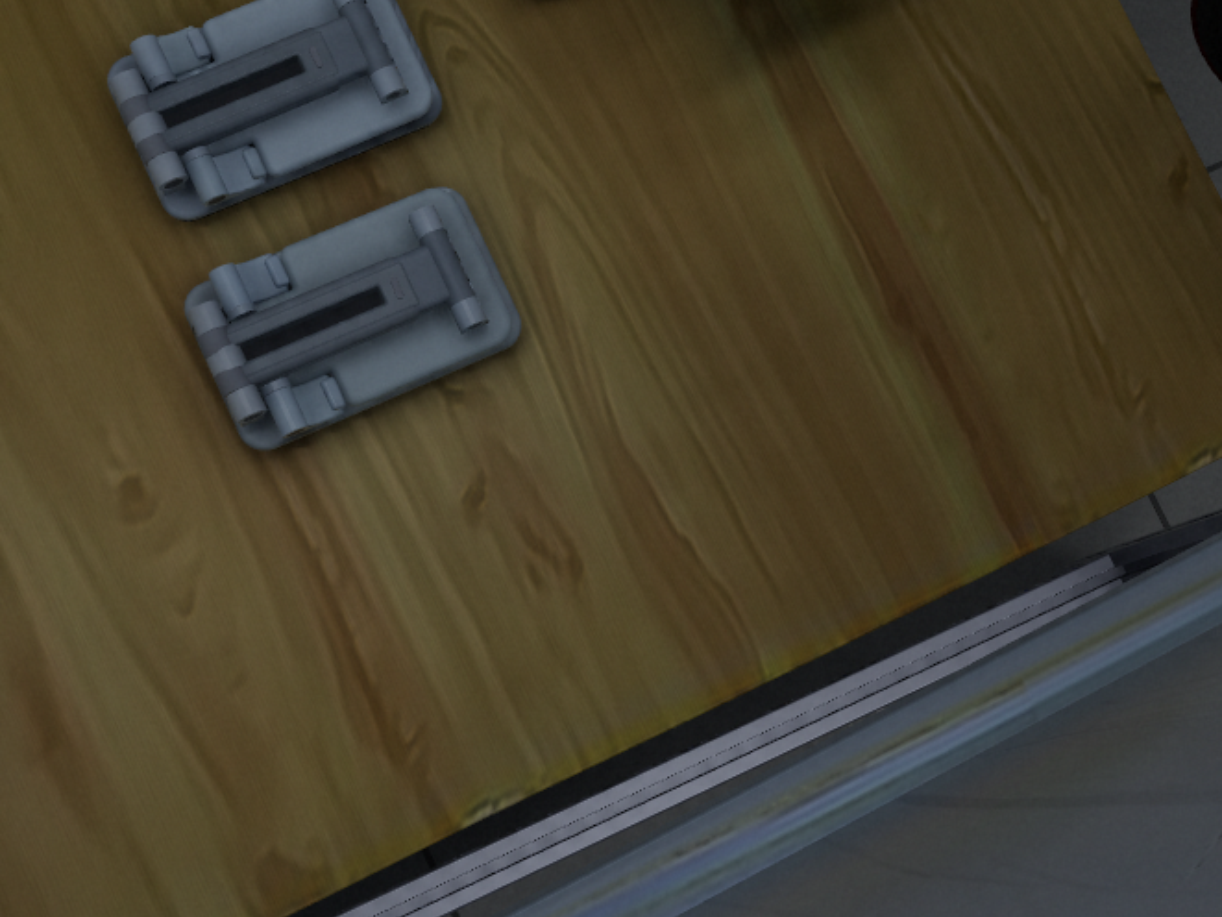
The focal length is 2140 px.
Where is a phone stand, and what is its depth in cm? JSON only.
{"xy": [204, 100], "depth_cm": 78.2}
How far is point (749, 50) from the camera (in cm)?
84.2
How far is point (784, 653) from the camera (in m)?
0.799
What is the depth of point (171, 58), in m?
0.784
